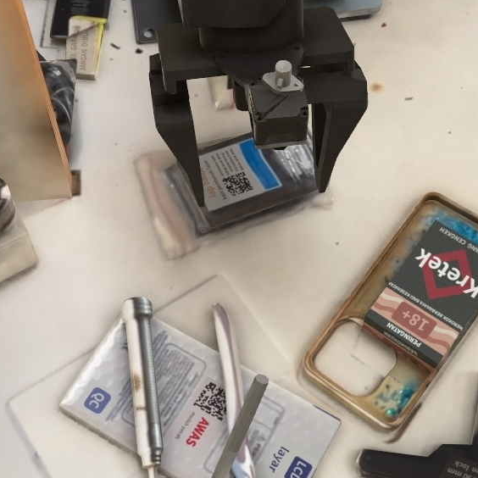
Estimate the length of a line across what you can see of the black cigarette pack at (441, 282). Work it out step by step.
Physical span ≈ 9.4 cm
Opposite edges: (394, 350), (471, 241)
Span in the image = √((471 - 394)² + (350 - 241)²) = 133 px
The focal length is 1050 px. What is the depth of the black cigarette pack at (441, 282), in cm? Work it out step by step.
Depth = focal length × physical span / span in the image = 1050 × 9.4 / 133 = 74.2 cm
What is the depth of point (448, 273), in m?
0.723
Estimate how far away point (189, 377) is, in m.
0.713
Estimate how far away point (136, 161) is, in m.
0.801
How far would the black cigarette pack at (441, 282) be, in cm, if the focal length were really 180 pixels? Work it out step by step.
Depth = focal length × physical span / span in the image = 180 × 9.4 / 133 = 12.7 cm
